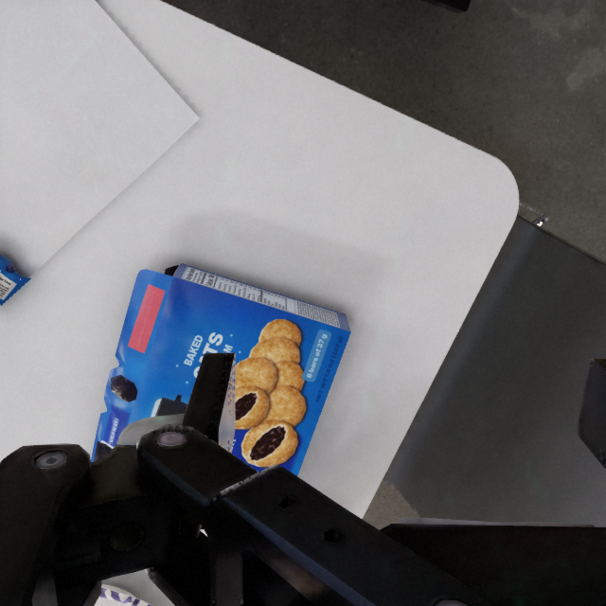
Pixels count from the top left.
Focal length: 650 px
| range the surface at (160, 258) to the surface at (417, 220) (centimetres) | 21.0 |
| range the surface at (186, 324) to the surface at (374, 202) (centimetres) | 17.8 |
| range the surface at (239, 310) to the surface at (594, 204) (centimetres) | 111.0 |
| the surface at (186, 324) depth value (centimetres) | 48.8 |
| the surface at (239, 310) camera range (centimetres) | 49.0 |
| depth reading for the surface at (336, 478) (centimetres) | 59.4 |
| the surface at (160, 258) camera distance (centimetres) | 51.3 |
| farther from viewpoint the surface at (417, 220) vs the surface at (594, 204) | surface at (594, 204) |
